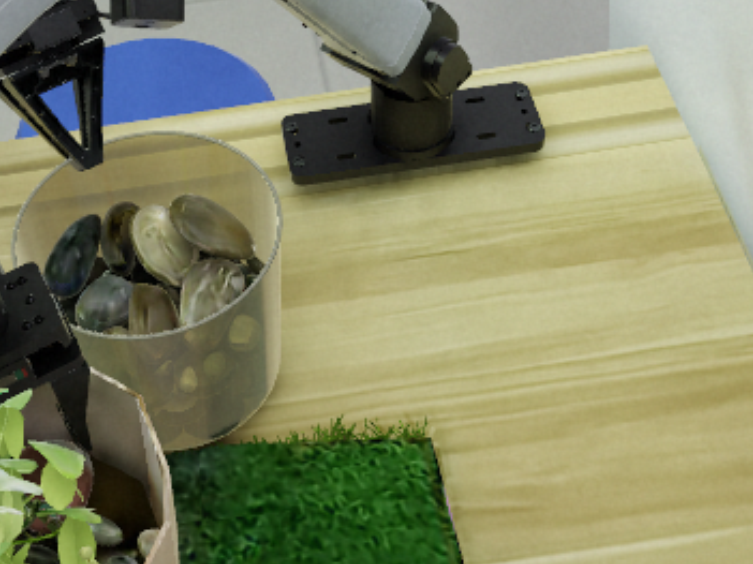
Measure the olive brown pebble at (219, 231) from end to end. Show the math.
True size ≈ 6.4 cm
Opposite edges: (169, 206), (254, 249)
Apparent size = √((254 - 169)² + (249 - 206)²) = 95 px
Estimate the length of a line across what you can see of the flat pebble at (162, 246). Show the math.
True size ≈ 5.3 cm
Opposite edges: (137, 212), (184, 276)
Apparent size = √((184 - 137)² + (276 - 212)²) = 79 px
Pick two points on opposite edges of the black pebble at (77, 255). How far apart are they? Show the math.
True size ≈ 2.9 cm
Opposite edges: (53, 246), (94, 262)
Apparent size = √((94 - 53)² + (262 - 246)²) = 44 px
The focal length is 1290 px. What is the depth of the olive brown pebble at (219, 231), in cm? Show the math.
Distance = focal length × true size / apparent size = 1290 × 6.4 / 95 = 86.9 cm
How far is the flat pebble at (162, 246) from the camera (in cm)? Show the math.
Distance = focal length × true size / apparent size = 1290 × 5.3 / 79 = 86.5 cm
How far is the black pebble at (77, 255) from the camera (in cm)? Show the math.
Distance = focal length × true size / apparent size = 1290 × 2.9 / 44 = 85.0 cm
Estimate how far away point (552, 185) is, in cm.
99.0
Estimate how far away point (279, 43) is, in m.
2.234
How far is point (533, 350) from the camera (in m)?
0.895
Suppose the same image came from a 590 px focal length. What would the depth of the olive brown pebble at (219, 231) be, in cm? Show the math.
Distance = focal length × true size / apparent size = 590 × 6.4 / 95 = 39.7 cm
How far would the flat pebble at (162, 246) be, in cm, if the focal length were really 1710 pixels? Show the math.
Distance = focal length × true size / apparent size = 1710 × 5.3 / 79 = 114.7 cm
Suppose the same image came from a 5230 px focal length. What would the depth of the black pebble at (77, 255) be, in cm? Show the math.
Distance = focal length × true size / apparent size = 5230 × 2.9 / 44 = 344.7 cm
